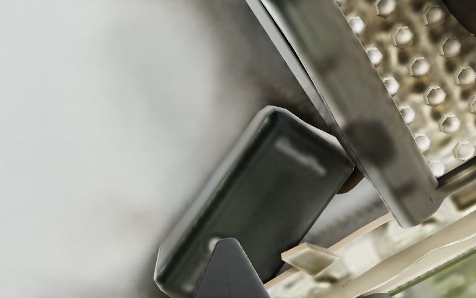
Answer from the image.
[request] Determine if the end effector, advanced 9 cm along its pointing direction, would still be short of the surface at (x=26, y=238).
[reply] no
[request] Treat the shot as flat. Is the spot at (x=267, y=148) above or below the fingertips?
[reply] above
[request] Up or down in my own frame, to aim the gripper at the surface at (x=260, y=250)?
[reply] down
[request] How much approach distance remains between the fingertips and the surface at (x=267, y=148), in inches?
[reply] about 1.6 in
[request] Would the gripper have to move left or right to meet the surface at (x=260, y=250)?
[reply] right
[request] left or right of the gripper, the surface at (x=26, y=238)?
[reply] left
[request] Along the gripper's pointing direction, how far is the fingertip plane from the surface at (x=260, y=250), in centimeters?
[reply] about 3.2 cm
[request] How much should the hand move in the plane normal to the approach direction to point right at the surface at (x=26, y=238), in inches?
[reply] 3.0 in left; 1.5 in down
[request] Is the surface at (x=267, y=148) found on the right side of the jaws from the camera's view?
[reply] yes
